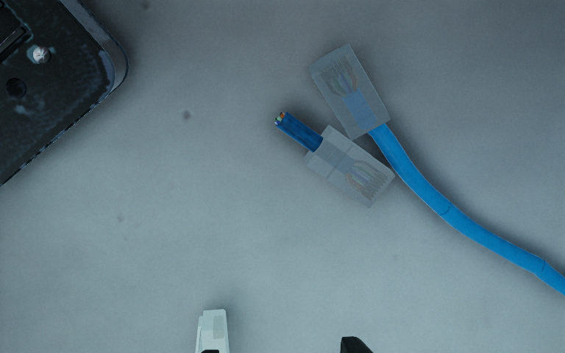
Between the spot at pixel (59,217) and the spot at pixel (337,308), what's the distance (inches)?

3 inches.

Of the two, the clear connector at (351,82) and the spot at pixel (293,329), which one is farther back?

The spot at pixel (293,329).

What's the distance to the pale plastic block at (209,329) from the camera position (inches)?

7 inches.

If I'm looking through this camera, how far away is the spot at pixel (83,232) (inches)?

7 inches.

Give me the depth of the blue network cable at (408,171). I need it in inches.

7 inches.

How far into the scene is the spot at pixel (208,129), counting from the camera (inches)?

7 inches.

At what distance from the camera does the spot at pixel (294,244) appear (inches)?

7 inches.

